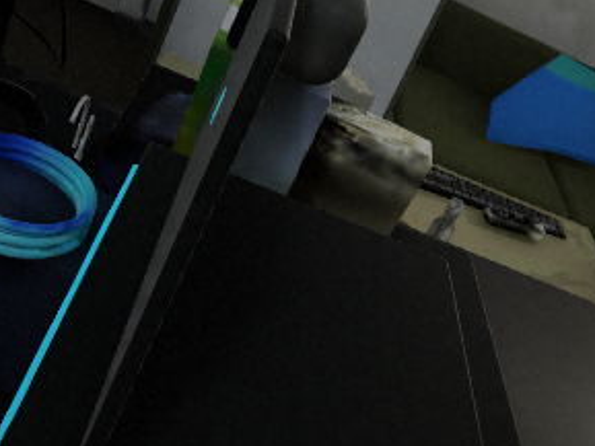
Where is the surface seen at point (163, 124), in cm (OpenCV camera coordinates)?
(-12.5, -9.3, 79.8)

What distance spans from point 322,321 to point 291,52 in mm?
229

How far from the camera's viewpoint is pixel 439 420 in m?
0.539

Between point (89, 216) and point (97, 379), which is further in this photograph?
point (89, 216)

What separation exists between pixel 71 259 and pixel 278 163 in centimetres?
24.3

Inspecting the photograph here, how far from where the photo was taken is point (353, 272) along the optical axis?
642 mm

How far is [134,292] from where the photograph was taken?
0.521 m

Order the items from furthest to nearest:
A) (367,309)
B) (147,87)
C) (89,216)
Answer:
(147,87) > (367,309) > (89,216)

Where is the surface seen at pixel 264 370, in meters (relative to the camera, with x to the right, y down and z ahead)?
(-0.019, 0.088, 0.510)

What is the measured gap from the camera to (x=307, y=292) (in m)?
0.595

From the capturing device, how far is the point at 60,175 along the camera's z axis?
0.601 metres

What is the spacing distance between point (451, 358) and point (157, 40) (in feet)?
5.463

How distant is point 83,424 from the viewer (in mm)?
426

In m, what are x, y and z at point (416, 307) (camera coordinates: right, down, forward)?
(0.091, 0.064, 0.639)

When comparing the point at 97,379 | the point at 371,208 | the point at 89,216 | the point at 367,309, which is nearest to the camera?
the point at 97,379

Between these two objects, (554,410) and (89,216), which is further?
(554,410)

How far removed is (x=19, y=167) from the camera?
0.601m

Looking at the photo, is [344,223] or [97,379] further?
[344,223]

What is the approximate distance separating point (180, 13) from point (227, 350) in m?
1.656

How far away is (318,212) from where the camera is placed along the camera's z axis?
696 millimetres

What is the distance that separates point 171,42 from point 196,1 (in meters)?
0.120

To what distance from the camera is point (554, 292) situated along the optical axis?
3.548 ft

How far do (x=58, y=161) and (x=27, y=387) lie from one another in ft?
0.682
